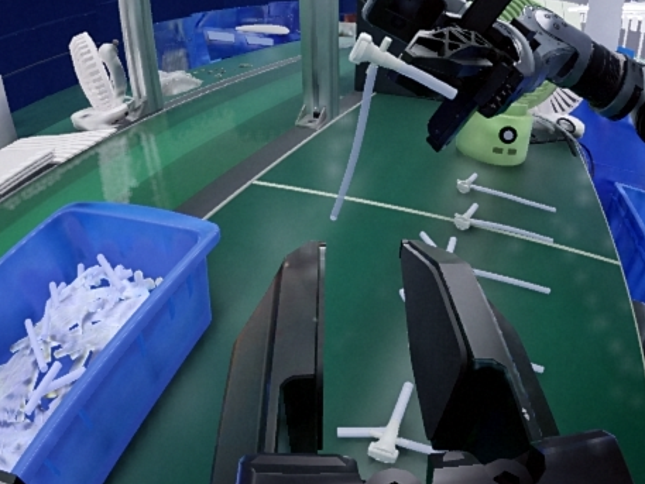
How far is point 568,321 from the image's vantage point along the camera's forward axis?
22.9 centimetres

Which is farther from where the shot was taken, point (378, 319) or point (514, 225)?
point (514, 225)

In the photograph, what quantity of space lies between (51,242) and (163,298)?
13.5 centimetres

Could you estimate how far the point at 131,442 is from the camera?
0.551ft

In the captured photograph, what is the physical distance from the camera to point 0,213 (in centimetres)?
39.7

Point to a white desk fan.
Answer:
(82, 120)

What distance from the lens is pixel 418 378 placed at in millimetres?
82

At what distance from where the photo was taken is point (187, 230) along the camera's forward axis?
0.216 m

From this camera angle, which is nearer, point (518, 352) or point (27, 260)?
point (518, 352)

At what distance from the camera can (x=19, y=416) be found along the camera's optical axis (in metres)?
0.163

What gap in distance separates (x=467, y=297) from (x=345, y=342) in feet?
0.536

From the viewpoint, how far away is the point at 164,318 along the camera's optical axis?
18.5 cm

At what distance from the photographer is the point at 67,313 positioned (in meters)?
0.209

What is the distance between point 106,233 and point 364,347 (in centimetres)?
18.1

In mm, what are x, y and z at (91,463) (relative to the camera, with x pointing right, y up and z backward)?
(-104, -95, -138)

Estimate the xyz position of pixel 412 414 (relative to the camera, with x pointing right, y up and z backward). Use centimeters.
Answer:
(4.5, -8.4, -18.2)

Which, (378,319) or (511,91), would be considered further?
(378,319)

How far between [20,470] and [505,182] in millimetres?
449
